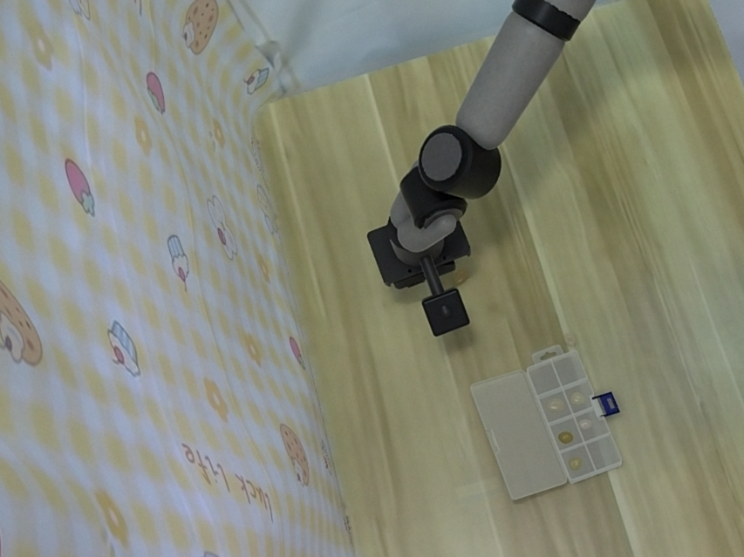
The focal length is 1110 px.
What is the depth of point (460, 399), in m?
1.28
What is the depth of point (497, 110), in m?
1.04
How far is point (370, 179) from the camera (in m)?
1.38
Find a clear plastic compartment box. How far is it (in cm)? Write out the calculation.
Position in the image: (527, 396)
Edge pixels: (489, 442), (613, 395)
Apparent span = sqrt((613 - 489)**2 + (442 - 395)**2) = 133 px
Actual span ~ 15.3 cm
Distance = focal length * actual span / apparent span = 1110 * 15.3 / 133 = 127.7 cm
